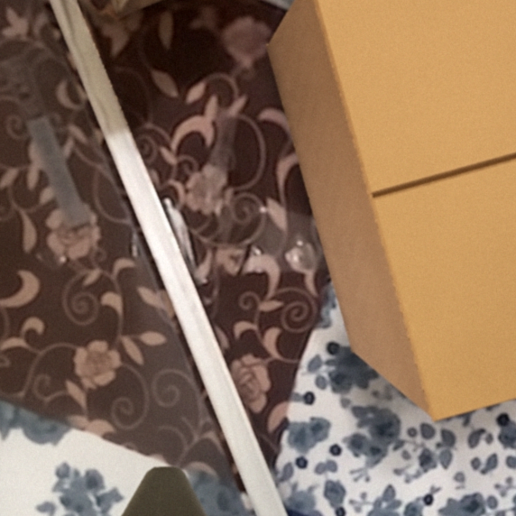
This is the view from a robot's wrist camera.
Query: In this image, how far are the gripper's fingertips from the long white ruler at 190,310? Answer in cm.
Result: Approx. 28.2cm
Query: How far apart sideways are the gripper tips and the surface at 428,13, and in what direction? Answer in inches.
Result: Right: 3.3in
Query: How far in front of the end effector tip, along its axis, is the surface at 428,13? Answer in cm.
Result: Approx. 18.8cm
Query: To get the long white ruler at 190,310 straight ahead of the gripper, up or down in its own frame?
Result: Down
